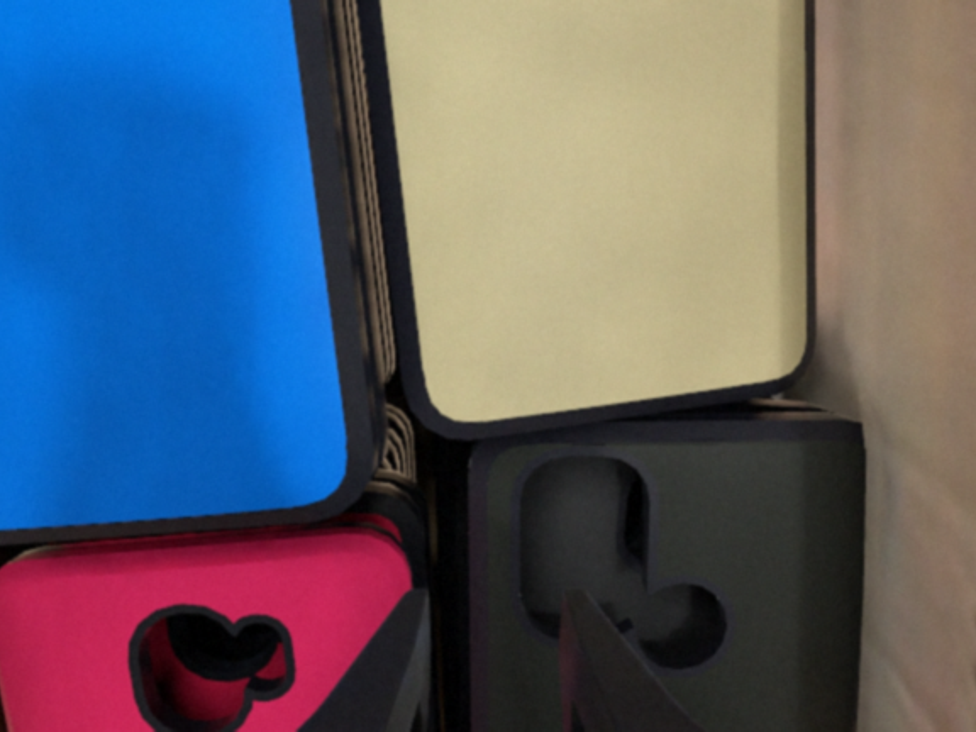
Question: If the end effector wanted to touch the surface at (282, 319), how should it shift along each of its own axes? Round it. Tell me briefly.
Answer: Move 3 centimetres left, 4 centimetres up and 1 centimetre forward.

Question: To get my fingers lined up with the surface at (55, 617), which way and how far do I move sideways? Round it. Tell me briefly.
Answer: About 7 centimetres left, I think.

Question: Depth of the surface at (55, 617) from the viewer? Round it. Tell me briefly.
Answer: Looks like 12 centimetres.

Question: The gripper needs to line up with the surface at (854, 541); what side-to-side move does that take? Round it. Tell me briefly.
Answer: Approximately 7 centimetres right.

